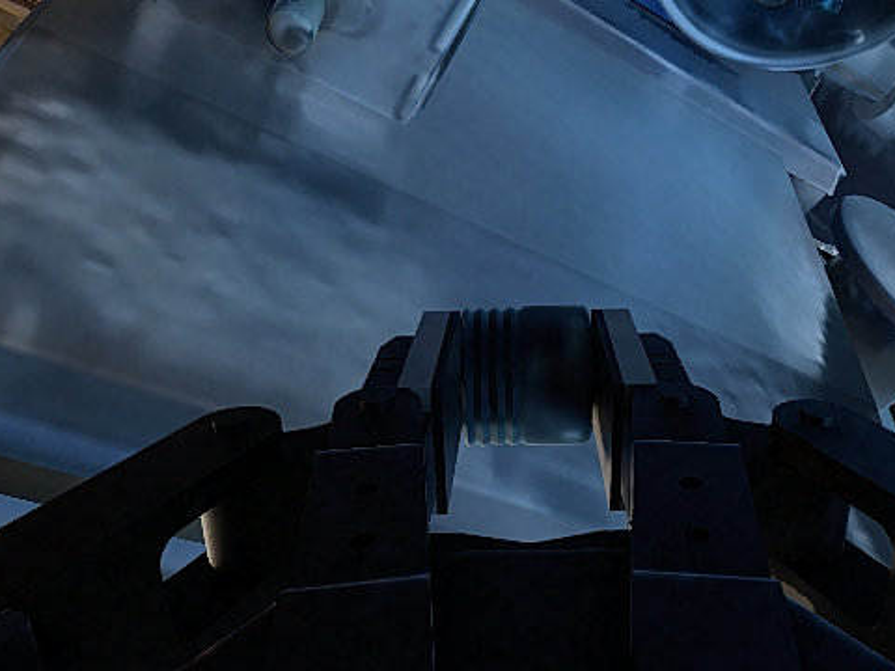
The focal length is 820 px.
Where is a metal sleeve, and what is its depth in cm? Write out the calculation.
Pixel: (528, 345)
Endpoints: (526, 305), (526, 445)
Apparent size = 445 - 305 = 140 px
True size ~ 2.8 cm
Depth = focal length * true size / apparent size = 820 * 2.8 / 140 = 16.4 cm
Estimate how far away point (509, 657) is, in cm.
7.1
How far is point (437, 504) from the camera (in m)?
0.129
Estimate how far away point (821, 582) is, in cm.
10.9
